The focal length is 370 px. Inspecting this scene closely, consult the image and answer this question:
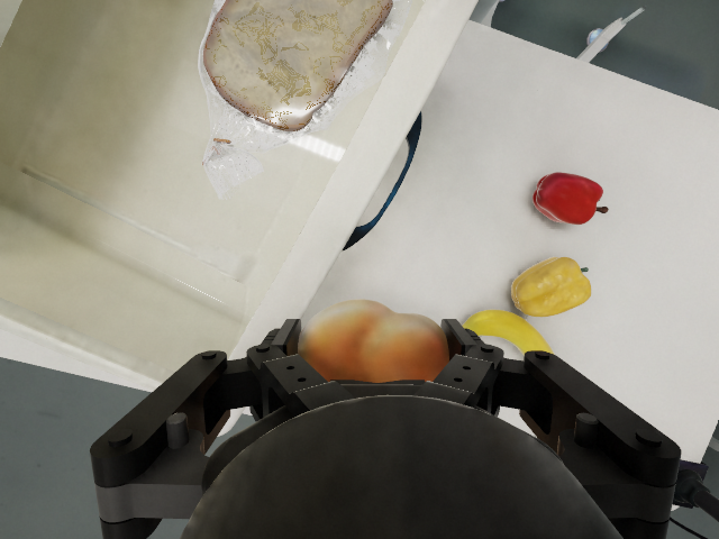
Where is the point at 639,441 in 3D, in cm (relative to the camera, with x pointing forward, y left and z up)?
(8.6, -6.6, -4.1)

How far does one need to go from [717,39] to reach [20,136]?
190.8 centimetres

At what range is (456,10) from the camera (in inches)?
7.89

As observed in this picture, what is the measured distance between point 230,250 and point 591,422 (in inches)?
12.31

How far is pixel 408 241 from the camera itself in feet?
1.69

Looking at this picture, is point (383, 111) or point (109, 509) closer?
point (109, 509)

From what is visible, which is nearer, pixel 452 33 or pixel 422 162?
pixel 452 33

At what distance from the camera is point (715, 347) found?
22.15 inches

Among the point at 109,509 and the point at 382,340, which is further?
the point at 382,340

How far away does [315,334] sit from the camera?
0.539ft

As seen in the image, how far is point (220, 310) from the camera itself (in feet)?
1.13

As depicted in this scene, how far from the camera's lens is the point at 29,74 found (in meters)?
0.30

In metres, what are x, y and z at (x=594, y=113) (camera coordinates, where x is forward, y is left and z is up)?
(0.510, -0.328, 0.217)

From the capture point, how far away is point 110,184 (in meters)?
0.32

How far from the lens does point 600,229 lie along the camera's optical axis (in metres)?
0.53

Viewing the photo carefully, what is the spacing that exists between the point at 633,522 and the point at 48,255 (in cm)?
36.0

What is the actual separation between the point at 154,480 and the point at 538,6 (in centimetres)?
158.2
